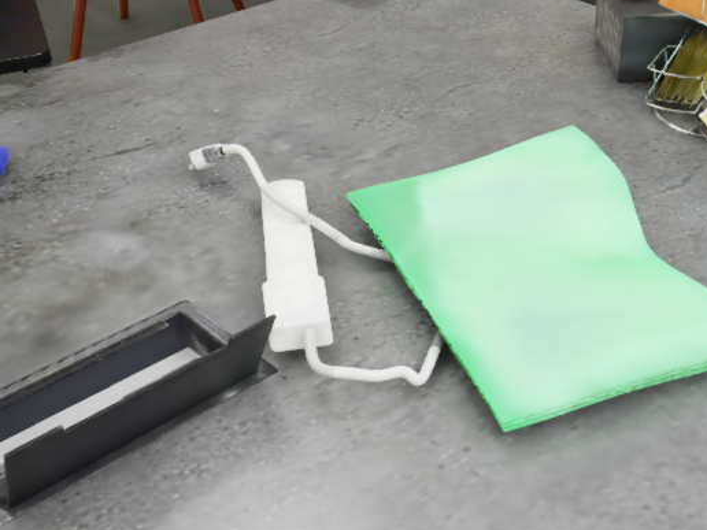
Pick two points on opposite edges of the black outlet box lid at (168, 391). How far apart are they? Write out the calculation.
Real span ≈ 20.0 cm
Edge pixels: (5, 482), (269, 336)
Span in the image = √((269 − 5)² + (482 − 336)²) = 302 px
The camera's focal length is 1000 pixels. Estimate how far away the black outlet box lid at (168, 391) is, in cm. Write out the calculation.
Depth = focal length × real span ÷ span in the image = 1000 × 20.0 ÷ 302 = 66.2 cm
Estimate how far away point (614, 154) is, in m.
1.053
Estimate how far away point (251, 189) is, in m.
1.006
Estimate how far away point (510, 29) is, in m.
1.340
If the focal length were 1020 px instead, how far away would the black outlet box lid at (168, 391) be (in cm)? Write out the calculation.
Depth = focal length × real span ÷ span in the image = 1020 × 20.0 ÷ 302 = 67.5 cm
